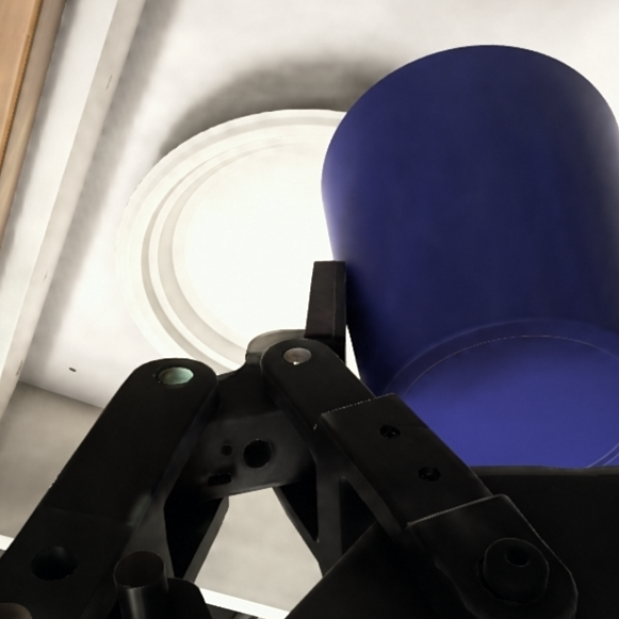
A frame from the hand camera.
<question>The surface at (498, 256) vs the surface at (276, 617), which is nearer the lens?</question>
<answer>surface at (498, 256)</answer>
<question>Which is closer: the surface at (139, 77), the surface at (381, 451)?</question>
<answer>surface at (381, 451)</answer>
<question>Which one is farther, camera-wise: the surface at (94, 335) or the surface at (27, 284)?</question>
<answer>surface at (94, 335)</answer>
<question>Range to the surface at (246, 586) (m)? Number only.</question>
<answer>0.426</answer>
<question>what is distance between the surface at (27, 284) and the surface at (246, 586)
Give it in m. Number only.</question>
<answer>0.232</answer>
